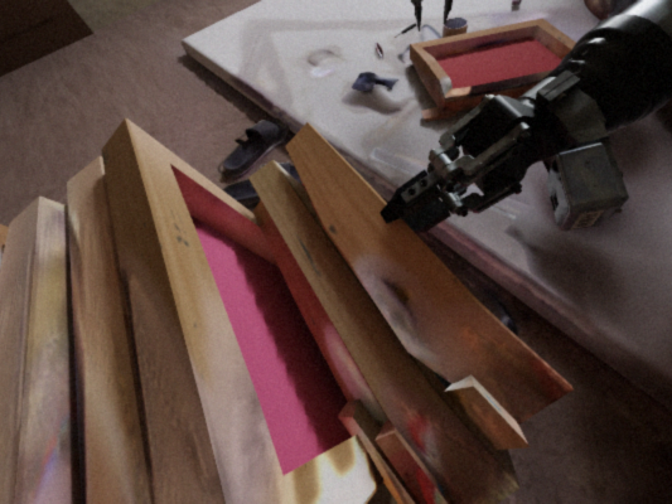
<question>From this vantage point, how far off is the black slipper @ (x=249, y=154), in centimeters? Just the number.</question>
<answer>95.1</answer>
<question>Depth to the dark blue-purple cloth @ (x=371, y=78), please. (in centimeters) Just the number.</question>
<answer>93.6</answer>
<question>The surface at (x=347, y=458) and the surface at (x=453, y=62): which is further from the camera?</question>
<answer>surface at (x=453, y=62)</answer>
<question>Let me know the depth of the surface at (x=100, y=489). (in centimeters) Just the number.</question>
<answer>13.3</answer>
